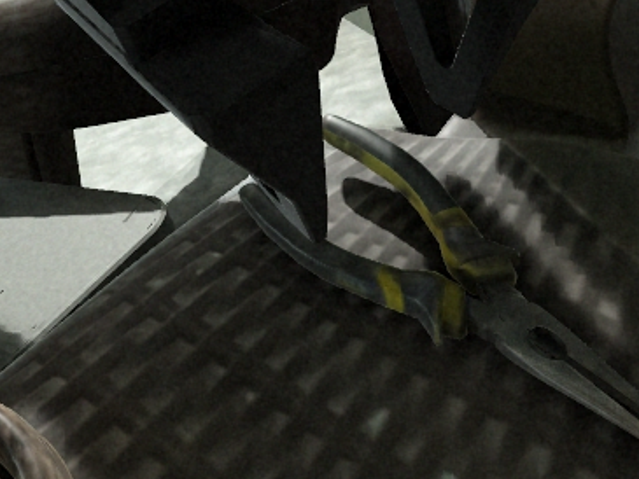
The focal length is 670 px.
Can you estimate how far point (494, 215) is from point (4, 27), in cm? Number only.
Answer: 53.3
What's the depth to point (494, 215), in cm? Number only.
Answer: 28.7
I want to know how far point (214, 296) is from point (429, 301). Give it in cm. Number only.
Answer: 9.1
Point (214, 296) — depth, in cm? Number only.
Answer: 28.3
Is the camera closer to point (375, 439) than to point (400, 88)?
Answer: yes
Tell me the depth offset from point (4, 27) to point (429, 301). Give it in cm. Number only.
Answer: -36.8
